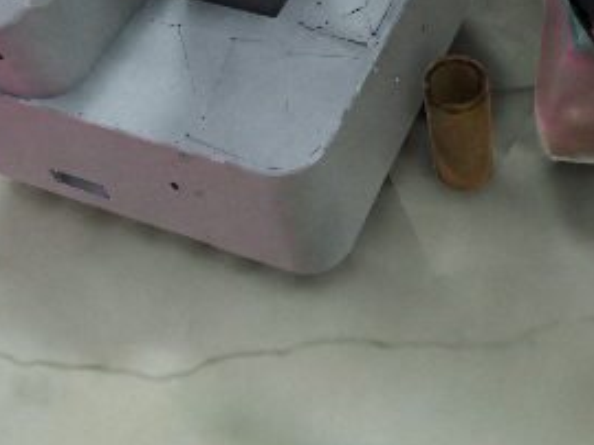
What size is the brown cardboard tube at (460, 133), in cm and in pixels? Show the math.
Actual size ≈ 16.9 cm
Edge pixels: (452, 55), (466, 191)
Apparent size = √((466 − 452)² + (191 − 55)²) = 137 px
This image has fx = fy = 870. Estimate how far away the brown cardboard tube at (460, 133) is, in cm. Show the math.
Distance from the camera = focal length × actual size ÷ apparent size = 870 × 16.9 ÷ 137 = 107.3 cm
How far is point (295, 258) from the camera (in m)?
0.934
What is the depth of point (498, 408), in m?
0.911
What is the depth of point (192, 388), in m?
0.958
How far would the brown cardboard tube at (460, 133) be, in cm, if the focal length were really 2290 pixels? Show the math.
Distance from the camera = focal length × actual size ÷ apparent size = 2290 × 16.9 ÷ 137 = 282.5 cm
